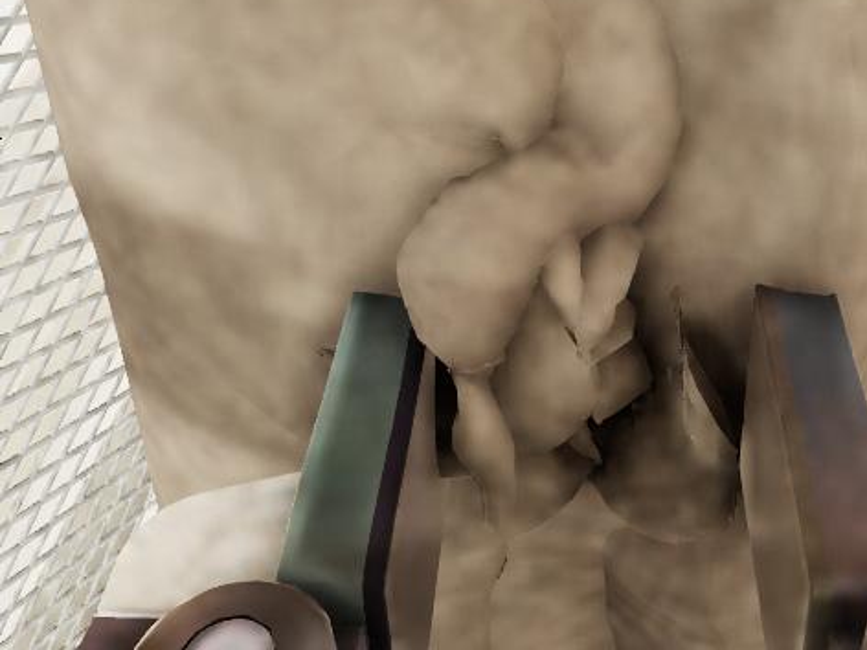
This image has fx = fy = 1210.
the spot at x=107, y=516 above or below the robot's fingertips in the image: Below
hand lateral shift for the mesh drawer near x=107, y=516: Left 80 mm
